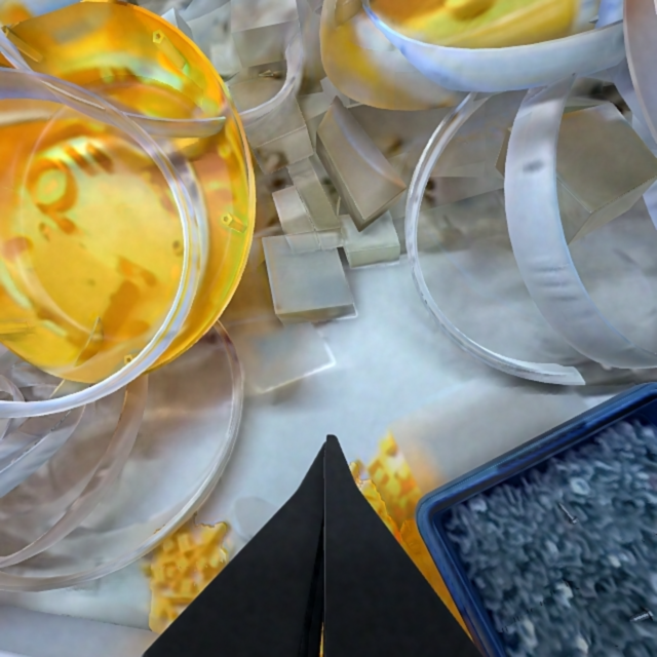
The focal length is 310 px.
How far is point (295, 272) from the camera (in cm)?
23.2
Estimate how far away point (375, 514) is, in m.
0.06
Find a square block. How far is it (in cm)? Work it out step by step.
Position in the image: (297, 291)
Edge pixels: (270, 283), (343, 270)
Apparent size = sqrt((343 - 270)^2 + (283 - 270)^2) = 74 px
Actual size ≈ 5.7 cm
Depth = focal length * actual size / apparent size = 310 * 5.7 / 74 = 23.9 cm
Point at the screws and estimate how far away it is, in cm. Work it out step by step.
Position in the image: (527, 562)
Edge pixels: (467, 575), (543, 535)
Apparent size = sqrt((543 - 467)^2 + (575 - 535)^2) = 86 px
Actual size ≈ 3.8 cm
Depth = focal length * actual size / apparent size = 310 * 3.8 / 86 = 13.7 cm
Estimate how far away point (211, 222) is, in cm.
18.5
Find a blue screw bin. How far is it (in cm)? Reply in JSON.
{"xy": [620, 407], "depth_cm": 12.7}
